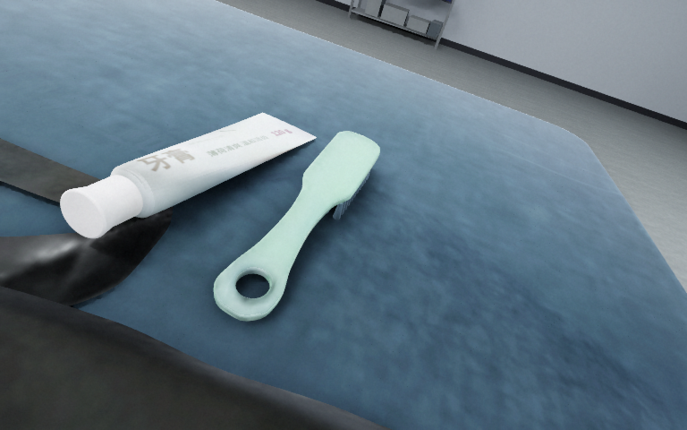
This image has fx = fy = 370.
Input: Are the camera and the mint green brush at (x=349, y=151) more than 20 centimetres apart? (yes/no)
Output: yes
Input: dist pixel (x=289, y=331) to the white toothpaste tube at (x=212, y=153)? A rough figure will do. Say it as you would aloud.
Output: eleven centimetres
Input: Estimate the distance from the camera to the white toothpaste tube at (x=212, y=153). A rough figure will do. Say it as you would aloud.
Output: twenty-one centimetres
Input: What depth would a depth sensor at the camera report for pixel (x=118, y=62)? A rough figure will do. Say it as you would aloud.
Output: thirty-two centimetres
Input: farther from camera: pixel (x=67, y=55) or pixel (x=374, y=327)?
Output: pixel (x=67, y=55)
